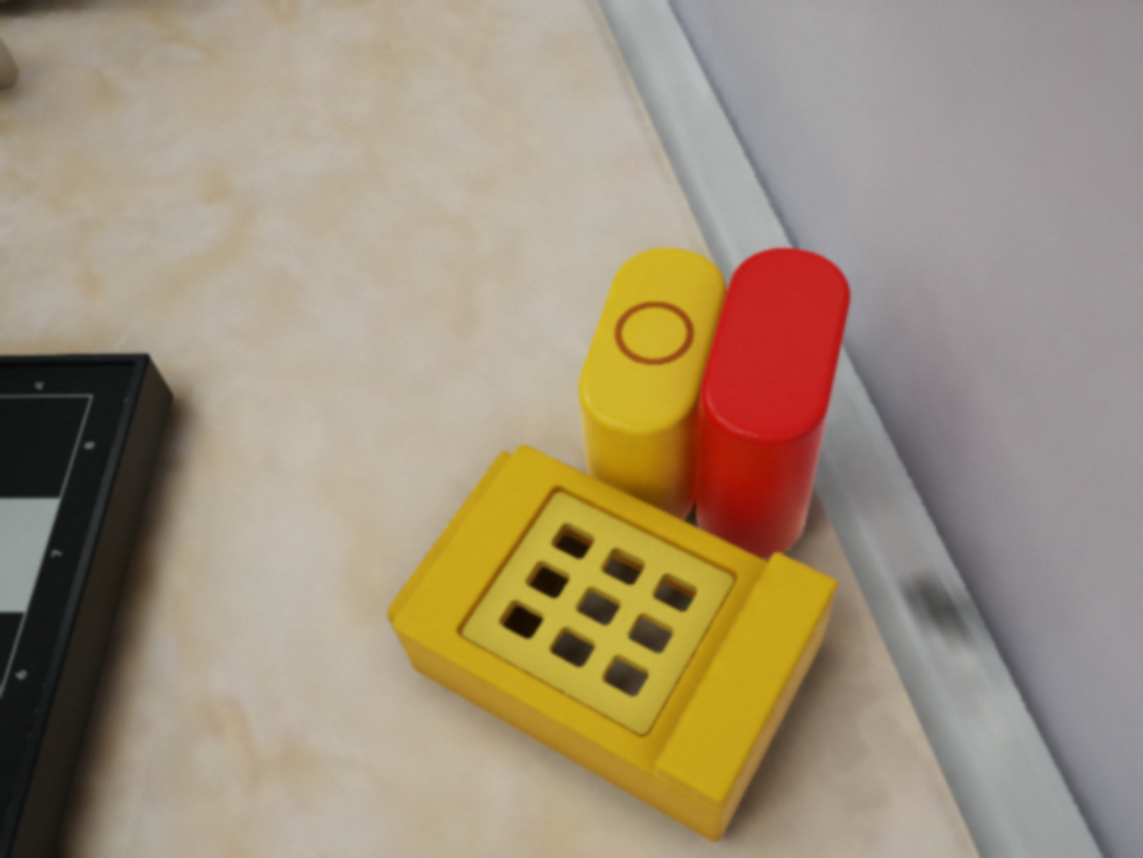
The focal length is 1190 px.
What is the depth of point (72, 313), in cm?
41.2
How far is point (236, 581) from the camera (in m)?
0.351
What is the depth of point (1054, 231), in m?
0.263
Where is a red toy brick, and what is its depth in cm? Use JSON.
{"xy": [745, 444], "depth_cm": 29.1}
